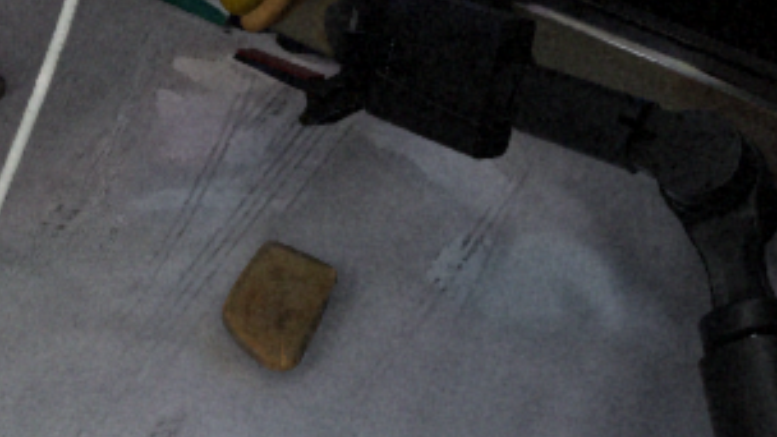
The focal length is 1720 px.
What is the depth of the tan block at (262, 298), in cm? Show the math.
Real span ≈ 8.5 cm
Opposite edges: (232, 283), (319, 327)
Span in the image = √((319 − 232)² + (327 − 283)²) = 97 px
Distance = focal length × real span / span in the image = 1720 × 8.5 / 97 = 150.7 cm
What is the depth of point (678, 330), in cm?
154.3
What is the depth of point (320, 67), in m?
1.780
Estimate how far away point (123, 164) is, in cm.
163.0
